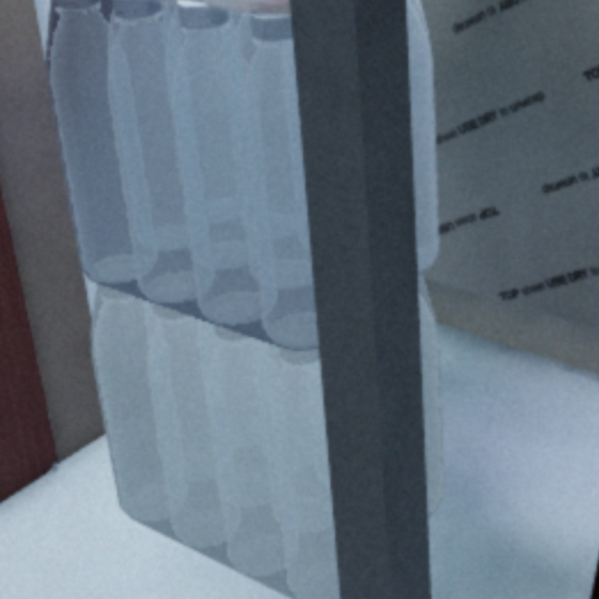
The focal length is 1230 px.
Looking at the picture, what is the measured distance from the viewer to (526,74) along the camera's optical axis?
103.7cm

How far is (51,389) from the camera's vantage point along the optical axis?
3.531 feet

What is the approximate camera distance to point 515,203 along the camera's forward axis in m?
1.101

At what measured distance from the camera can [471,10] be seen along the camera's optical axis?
3.432 ft

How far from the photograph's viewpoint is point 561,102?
1.026 m

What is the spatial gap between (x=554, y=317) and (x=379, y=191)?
564 millimetres

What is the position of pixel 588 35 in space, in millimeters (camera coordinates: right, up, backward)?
(232, 212, -983)

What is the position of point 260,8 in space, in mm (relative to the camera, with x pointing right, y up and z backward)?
(-23, 173, -726)

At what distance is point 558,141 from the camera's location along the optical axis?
104.3cm

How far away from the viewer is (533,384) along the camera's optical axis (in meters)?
1.158

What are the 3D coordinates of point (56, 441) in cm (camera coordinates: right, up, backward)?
(-21.5, -12.6, -109.7)

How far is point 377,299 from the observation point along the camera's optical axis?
0.673 meters

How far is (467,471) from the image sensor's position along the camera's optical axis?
1.049 m
